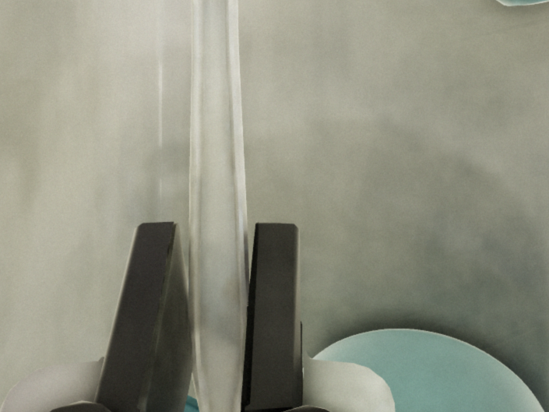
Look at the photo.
The distance between the lens and the white plastic utensil at <222, 277> is 11.7 centimetres.
Measured from the camera, the surface at <166, 47> is 16.9 centimetres away.
From where the picture was taken, the surface at <240, 265> is about 11.5 centimetres away.
The depth at the surface at <426, 178> is 17.4 centimetres.
The direct distance between the white plastic utensil at <222, 277> and the surface at <528, 177> works out to 8.6 centimetres.
From where the picture was taken, the surface at <146, 71> is about 17.0 centimetres away.
In this photo, of the surface at <312, 158> and the surface at <423, 403>, the one closer to the camera is the surface at <423, 403>.
The depth of the surface at <528, 177> is 16.6 centimetres.
